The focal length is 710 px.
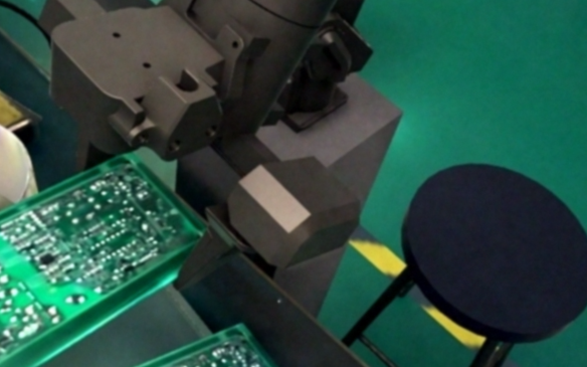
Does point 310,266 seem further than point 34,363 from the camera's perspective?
Yes

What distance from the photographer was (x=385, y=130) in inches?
25.61

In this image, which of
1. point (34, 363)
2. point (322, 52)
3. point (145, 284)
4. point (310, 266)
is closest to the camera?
point (34, 363)

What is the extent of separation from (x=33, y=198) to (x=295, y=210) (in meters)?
0.159

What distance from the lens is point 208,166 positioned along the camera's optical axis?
26.35 inches

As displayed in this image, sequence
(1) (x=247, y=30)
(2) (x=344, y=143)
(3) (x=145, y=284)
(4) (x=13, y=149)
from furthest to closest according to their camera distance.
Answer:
1. (2) (x=344, y=143)
2. (4) (x=13, y=149)
3. (3) (x=145, y=284)
4. (1) (x=247, y=30)

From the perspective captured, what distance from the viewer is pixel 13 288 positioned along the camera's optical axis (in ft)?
1.177

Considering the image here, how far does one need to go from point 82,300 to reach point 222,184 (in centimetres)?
31.4

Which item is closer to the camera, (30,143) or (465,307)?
(30,143)

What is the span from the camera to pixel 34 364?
1.105ft

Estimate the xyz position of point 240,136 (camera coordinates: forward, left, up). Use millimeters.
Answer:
(348, 25, 22)

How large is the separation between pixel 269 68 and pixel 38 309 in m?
0.159

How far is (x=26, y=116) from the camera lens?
1.779 feet

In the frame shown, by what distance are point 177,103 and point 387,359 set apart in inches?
38.35

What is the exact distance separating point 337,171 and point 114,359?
272 mm

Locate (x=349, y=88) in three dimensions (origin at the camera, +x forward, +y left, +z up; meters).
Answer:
(0.661, -0.052, 0.087)

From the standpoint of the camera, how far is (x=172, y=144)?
291mm

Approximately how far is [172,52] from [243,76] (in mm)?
32

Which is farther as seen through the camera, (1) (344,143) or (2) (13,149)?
(1) (344,143)

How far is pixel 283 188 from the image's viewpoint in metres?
0.316

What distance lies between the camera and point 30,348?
34.1cm

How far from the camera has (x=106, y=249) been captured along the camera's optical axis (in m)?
0.382

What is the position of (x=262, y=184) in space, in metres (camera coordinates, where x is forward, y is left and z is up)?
(0.318, 0.013, -0.001)
